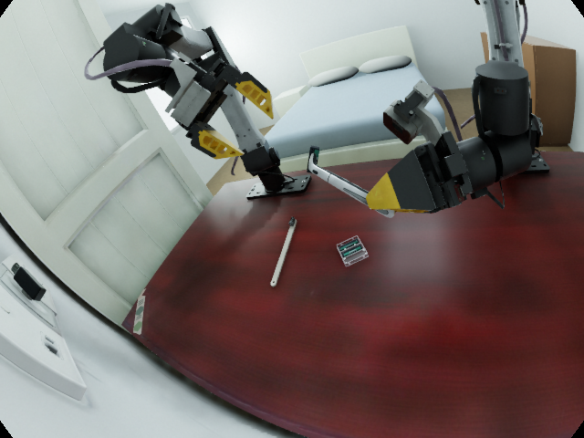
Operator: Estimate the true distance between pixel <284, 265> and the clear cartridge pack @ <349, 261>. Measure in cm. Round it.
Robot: Somewhere around 13 centimeters.
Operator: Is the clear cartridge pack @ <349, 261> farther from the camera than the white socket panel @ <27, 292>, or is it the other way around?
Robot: Looks like the clear cartridge pack.
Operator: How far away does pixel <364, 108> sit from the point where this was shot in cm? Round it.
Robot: 167 centimeters from the camera.
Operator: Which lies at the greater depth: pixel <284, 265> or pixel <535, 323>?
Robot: pixel <284, 265>
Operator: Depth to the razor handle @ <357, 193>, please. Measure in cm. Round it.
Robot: It's 25 centimeters away.
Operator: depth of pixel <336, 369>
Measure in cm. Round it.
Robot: Approximately 28 centimeters.
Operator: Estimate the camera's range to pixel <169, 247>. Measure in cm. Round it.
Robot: That's 73 centimeters.
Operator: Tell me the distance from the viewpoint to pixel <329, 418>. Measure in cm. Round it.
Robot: Close to 23 centimeters.
